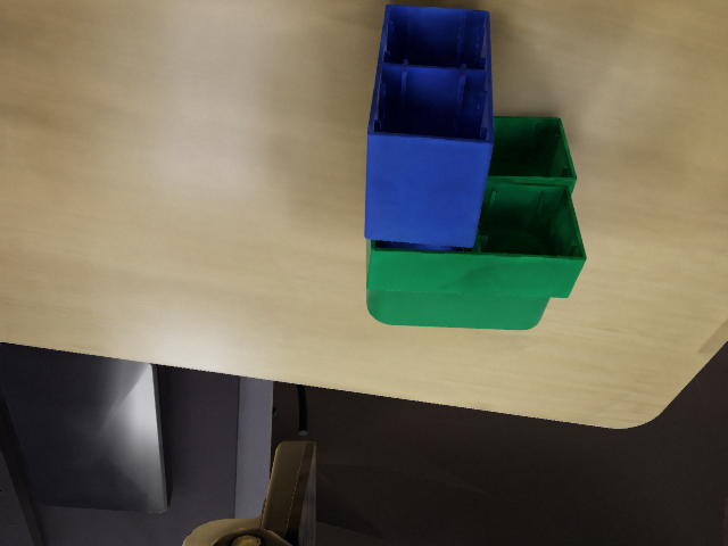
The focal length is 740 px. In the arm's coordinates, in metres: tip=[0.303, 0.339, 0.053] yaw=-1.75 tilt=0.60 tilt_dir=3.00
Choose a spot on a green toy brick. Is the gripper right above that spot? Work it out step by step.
Green toy brick: pixel (534, 265)
Where the gripper would land: (478, 261)
Error right in the picture: about 0.017 m
Error up in the picture: about -0.002 m
Picture right, in the arm's axes = (cos(yaw), sin(yaw)) = (cos(-1.75), sin(-1.75)) = (-0.178, -0.984)
Picture up, in the arm's axes = (-sin(yaw), cos(yaw)) = (0.984, -0.178)
Move = error right * picture right + error up * picture up = 0.017 * (-0.178, -0.984) + (-0.002) * (0.984, -0.178) = (-0.005, -0.016) m
Goal = tip + move = (0.303, 0.339) + (-0.005, -0.016) = (0.298, 0.323) m
Length of the move = sqrt((-0.005)^2 + (-0.016)^2) = 0.017 m
Lined up (within 0.02 m)? 0.017 < 0.02, so yes
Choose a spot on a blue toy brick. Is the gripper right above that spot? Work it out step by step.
Blue toy brick: pixel (435, 207)
Where the gripper would land: (478, 261)
Error right in the picture: about -0.014 m
Error up in the picture: about 0.022 m
Picture right, in the arm's axes = (cos(yaw), sin(yaw)) = (cos(-1.75), sin(-1.75)) = (-0.178, -0.984)
Picture up, in the arm's axes = (-sin(yaw), cos(yaw)) = (0.984, -0.178)
Move = error right * picture right + error up * picture up = -0.014 * (-0.178, -0.984) + 0.022 * (0.984, -0.178) = (0.024, 0.010) m
Goal = tip + move = (0.303, 0.339) + (0.024, 0.010) = (0.327, 0.349) m
Length of the move = sqrt(0.024^2 + 0.010^2) = 0.026 m
Lined up (within 0.02 m)? 0.026 >= 0.02, so no
